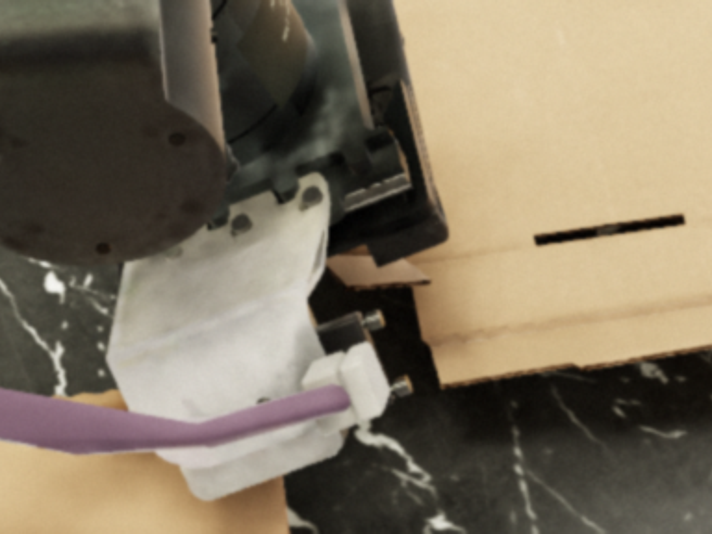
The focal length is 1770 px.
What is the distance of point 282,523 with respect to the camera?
46.3 centimetres

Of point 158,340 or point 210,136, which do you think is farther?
point 158,340

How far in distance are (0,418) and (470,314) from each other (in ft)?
0.724

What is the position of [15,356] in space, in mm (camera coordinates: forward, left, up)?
(563, 108, -28)

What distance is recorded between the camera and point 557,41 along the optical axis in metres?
0.614

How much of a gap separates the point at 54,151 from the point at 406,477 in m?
0.210

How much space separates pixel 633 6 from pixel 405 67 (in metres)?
0.151

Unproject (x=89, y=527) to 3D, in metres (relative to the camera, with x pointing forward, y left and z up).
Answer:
(0.461, 0.069, -0.068)

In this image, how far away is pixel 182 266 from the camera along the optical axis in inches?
17.92

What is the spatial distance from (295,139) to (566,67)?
0.553ft

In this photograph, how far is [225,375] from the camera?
43.0 centimetres

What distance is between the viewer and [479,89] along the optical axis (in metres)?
0.603

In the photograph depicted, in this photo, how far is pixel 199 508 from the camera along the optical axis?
466mm

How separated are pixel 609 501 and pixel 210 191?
20.7 centimetres

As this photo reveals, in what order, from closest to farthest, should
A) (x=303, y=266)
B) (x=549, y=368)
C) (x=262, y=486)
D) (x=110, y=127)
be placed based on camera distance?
(x=110, y=127) → (x=303, y=266) → (x=262, y=486) → (x=549, y=368)

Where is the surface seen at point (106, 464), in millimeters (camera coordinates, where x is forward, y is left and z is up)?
(474, 66, -53)

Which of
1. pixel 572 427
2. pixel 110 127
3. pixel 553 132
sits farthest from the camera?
pixel 553 132

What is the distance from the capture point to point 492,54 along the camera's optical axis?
613 mm

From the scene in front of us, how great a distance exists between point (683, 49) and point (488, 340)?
0.468 ft

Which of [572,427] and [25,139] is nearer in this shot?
[25,139]

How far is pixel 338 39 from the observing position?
48.0cm

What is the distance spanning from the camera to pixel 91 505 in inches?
18.34

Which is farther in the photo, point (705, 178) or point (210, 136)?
point (705, 178)
